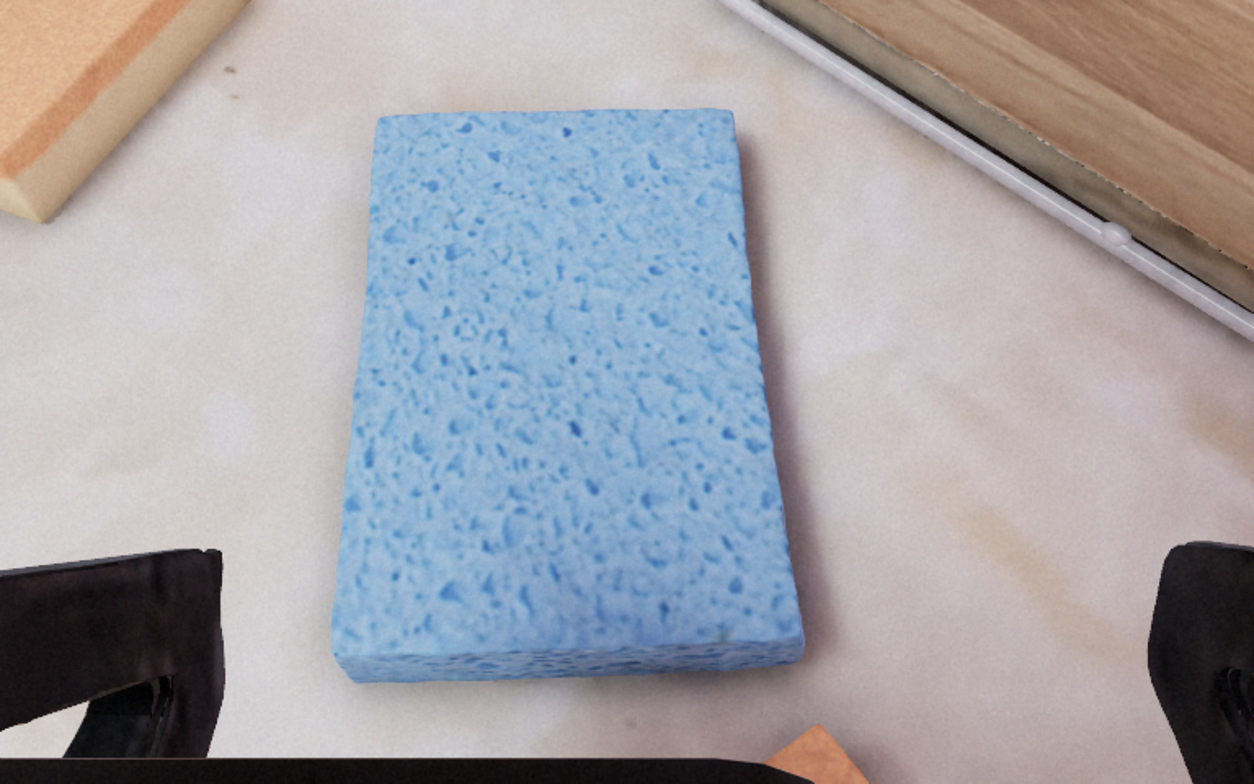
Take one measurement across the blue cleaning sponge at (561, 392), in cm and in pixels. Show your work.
Physical size ≈ 7.2 cm
Endpoints: (353, 399), (763, 386)
Size in the image = √((763 − 353)² + (399 − 386)²) = 410 px
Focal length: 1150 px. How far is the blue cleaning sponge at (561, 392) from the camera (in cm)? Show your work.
Distance from the camera = focal length × physical size / size in the image = 1150 × 7.2 / 410 = 20.2 cm
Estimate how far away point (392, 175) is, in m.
0.229
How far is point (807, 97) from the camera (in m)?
0.261
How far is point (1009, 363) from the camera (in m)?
0.224
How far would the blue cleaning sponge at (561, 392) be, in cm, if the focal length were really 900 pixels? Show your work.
Distance from the camera = focal length × physical size / size in the image = 900 × 7.2 / 410 = 15.8 cm
